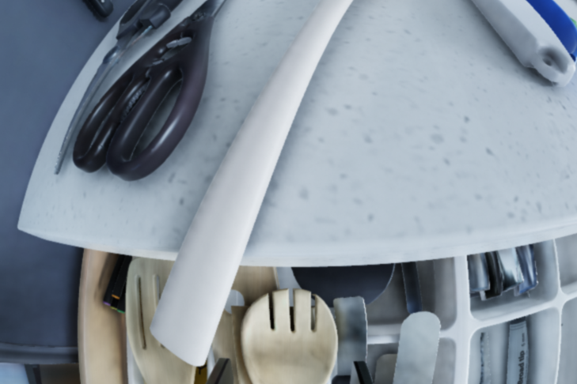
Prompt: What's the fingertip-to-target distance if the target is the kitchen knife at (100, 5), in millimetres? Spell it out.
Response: four hundred one millimetres

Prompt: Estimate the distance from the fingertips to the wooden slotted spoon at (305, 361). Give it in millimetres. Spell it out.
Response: fourteen millimetres

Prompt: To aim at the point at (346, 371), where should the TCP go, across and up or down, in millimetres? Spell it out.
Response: thirty-seven millimetres to the right / twenty-one millimetres down

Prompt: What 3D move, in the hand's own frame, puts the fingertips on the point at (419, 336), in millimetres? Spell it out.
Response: eighty-four millimetres to the right / eight millimetres up / twelve millimetres forward

